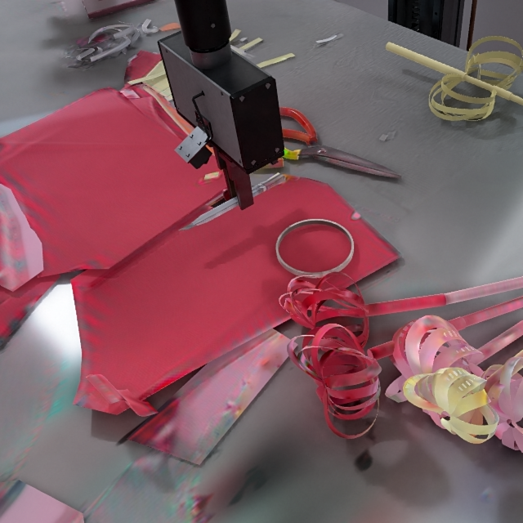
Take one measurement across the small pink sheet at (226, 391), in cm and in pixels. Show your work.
Actual span ≈ 15.7 cm
Opposite edges: (162, 451), (286, 336)
Span in the image = sqrt((286 - 162)^2 + (451 - 336)^2) = 169 px
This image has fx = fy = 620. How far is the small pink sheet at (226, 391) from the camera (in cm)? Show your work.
Distance from the camera = focal length * actual span / span in the image = 620 * 15.7 / 169 = 57.6 cm
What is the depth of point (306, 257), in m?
0.659
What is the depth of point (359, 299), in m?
0.562
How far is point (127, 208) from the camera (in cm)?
74.3
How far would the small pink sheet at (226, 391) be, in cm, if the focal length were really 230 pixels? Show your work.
Distance from the camera = focal length * actual span / span in the image = 230 * 15.7 / 169 = 21.4 cm
